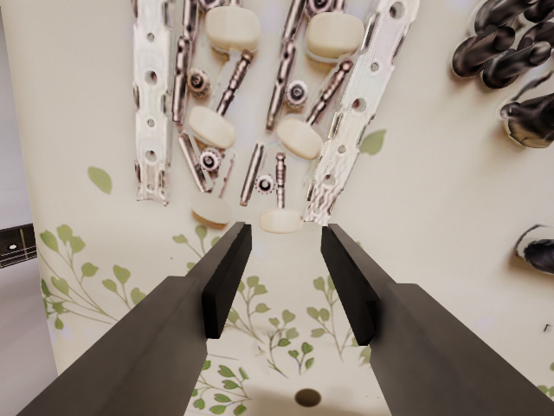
[request] Guess how far the black bushing at (497, 70) is from the lens.
[reply] ~7.5 centimeters
[request] What distance is there between the spot at pixel (140, 92) and the spot at pixel (12, 231)?
[reply] ~34.3 centimeters
[request] Length of the straight line joining the metal tuner strip at (387, 45) and the cream tuner key at (277, 224)?
[reply] ~9.0 centimeters
[request] how far away is the metal tuner strip at (387, 45) from the camera in this shot
[reply] ~7.5 centimeters
[request] Please estimate how far the spot at pixel (320, 199) lies from the black bushing at (497, 70).
[reply] ~8.9 centimeters
[request] Depth to the cream tuner key at (277, 224), please.
[reply] ~9.4 centimeters
